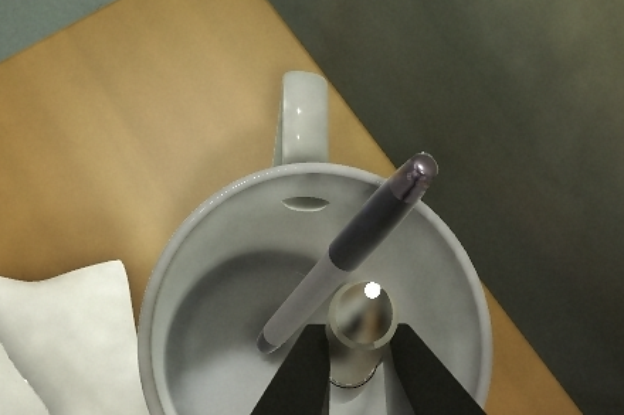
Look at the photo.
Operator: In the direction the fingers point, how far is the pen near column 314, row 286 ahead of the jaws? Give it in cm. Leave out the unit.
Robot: 8.0
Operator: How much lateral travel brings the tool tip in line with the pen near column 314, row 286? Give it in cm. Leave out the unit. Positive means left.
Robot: 0.8
